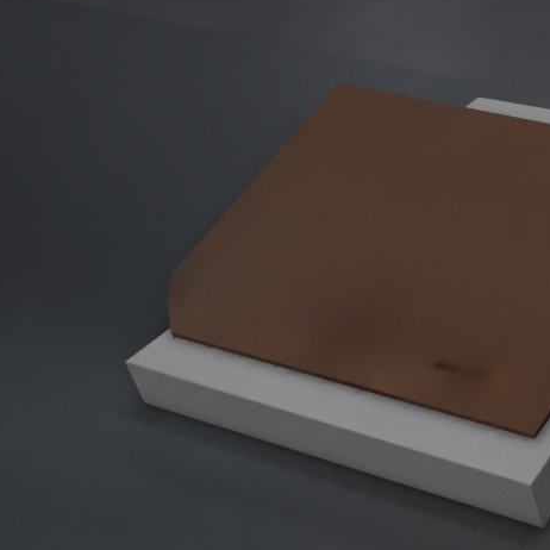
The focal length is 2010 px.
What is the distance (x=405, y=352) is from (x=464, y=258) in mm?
254

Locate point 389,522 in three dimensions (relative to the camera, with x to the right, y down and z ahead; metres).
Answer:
(0.197, 0.425, 3.445)

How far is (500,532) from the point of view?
3.35 m

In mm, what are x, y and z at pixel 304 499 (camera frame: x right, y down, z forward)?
(51, 396, 3549)

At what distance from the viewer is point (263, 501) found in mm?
3575

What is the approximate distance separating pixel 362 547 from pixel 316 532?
0.326ft

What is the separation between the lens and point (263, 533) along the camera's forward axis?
3.51 meters

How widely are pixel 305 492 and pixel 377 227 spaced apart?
580 millimetres

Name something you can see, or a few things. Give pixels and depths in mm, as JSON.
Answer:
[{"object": "brown board", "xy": [513, 256], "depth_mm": 3681}]

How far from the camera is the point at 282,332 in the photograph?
370.8cm

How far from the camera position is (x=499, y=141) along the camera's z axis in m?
3.96

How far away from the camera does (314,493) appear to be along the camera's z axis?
355.2 cm

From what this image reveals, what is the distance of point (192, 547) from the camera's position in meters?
3.54

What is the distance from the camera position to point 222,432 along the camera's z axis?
374.6 cm
